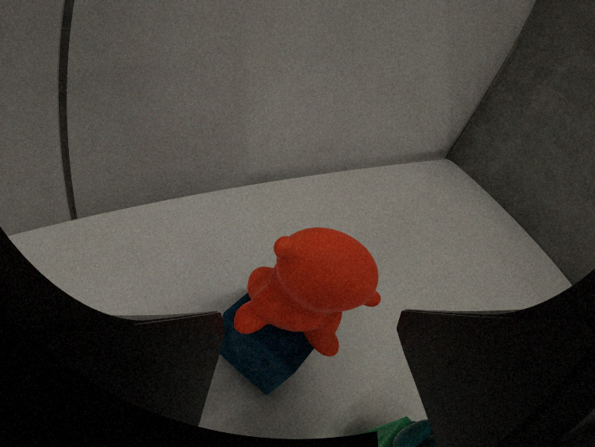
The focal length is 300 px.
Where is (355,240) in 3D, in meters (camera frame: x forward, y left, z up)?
(0.134, -0.026, -0.008)

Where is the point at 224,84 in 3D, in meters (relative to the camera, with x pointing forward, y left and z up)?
(0.238, 0.063, 0.119)

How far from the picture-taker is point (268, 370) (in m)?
0.173

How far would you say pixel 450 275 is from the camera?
15.00 inches

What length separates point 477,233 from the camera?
1.715ft

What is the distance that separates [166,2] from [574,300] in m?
0.243

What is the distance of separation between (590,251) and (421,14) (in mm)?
759

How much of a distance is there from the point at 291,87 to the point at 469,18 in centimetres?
35.7

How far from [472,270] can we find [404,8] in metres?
0.384

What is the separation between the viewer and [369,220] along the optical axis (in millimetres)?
399

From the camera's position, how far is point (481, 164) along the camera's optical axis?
2.479 feet

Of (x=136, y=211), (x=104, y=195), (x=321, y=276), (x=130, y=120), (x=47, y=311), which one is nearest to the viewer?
(x=47, y=311)

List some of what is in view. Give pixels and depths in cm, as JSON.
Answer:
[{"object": "orange toy", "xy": [328, 272], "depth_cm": 12.3}]

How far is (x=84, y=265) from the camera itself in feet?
0.660

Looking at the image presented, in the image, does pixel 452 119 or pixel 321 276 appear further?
pixel 452 119

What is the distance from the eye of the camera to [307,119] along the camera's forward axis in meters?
0.338

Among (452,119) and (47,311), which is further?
(452,119)

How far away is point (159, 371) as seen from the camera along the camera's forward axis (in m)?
0.062
